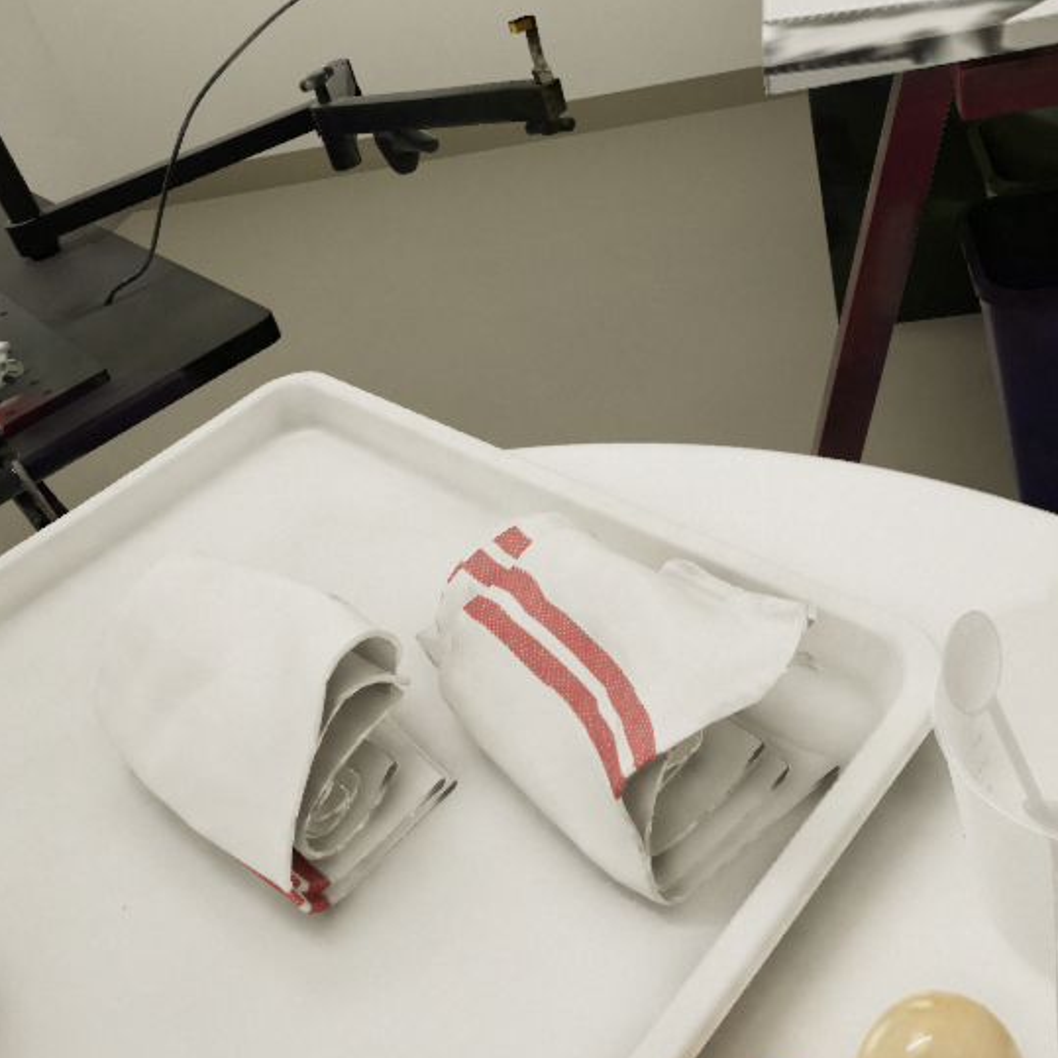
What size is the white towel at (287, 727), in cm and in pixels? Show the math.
Real size ≈ 15.5 cm
Opposite edges: (131, 585), (406, 834)
Apparent size = √((406 - 131)² + (834 - 585)²) = 371 px
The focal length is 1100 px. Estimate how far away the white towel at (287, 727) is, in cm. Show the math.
Distance from the camera = focal length × real size / apparent size = 1100 × 15.5 / 371 = 46.0 cm
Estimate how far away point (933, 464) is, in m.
1.615
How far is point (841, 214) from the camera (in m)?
1.834
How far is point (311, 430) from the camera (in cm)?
66.5
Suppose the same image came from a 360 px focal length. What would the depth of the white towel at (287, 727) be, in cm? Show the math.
Distance from the camera = focal length × real size / apparent size = 360 × 15.5 / 371 = 15.0 cm
